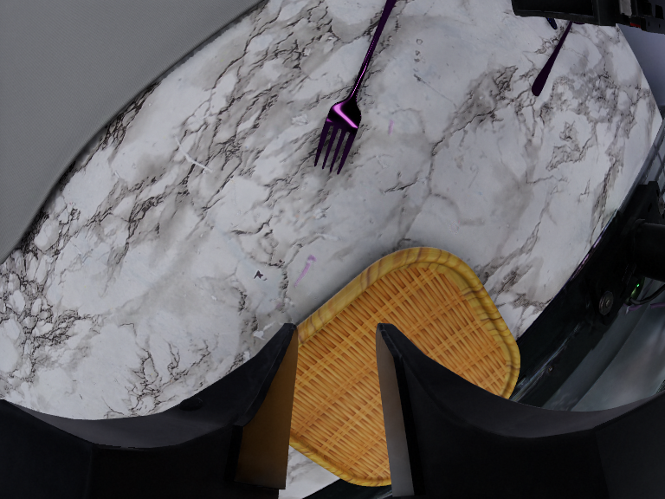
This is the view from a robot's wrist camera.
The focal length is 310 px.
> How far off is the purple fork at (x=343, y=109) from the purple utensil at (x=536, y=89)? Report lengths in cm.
19.1 centimeters
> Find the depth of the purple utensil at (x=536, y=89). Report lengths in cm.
21.7 centimeters
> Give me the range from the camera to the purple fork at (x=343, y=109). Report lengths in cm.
20.4 centimeters
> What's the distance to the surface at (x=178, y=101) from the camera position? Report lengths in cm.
19.1 centimeters
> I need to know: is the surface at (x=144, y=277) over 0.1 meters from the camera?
yes
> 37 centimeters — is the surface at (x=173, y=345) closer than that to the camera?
yes
